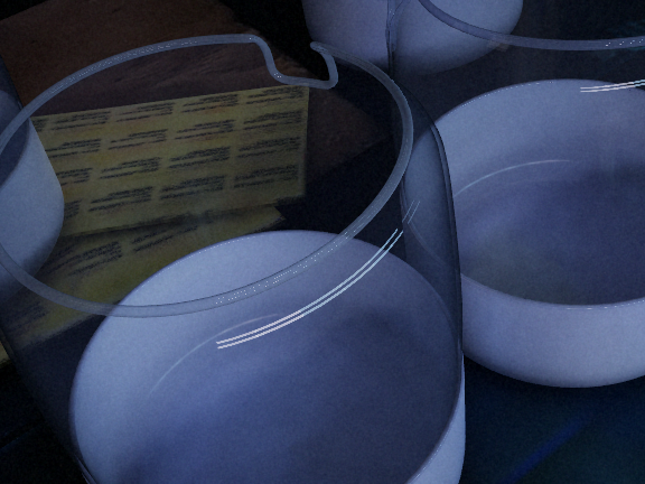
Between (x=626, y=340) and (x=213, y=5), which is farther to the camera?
(x=213, y=5)

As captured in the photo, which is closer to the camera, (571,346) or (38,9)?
(571,346)

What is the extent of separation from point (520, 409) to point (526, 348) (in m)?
0.041

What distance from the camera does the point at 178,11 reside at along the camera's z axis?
2.510 ft

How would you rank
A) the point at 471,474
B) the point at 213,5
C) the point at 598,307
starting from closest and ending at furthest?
the point at 598,307 → the point at 471,474 → the point at 213,5

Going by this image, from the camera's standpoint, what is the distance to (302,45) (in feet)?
2.318

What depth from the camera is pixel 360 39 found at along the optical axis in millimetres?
632

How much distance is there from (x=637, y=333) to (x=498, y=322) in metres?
0.064

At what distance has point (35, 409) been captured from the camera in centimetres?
48.2

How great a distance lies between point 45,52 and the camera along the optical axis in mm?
746

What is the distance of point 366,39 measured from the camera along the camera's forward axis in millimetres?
629

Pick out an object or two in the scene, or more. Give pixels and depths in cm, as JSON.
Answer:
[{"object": "clear white container", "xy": [259, 236], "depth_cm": 44.7}]

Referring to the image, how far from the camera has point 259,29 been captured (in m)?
0.733

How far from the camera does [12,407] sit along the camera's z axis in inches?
19.12

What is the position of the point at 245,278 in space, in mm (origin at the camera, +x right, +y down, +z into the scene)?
(-41, 20, 466)

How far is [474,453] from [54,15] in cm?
57.5

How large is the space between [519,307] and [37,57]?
515mm

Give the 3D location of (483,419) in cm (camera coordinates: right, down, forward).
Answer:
(8.1, 9.0, 43.6)
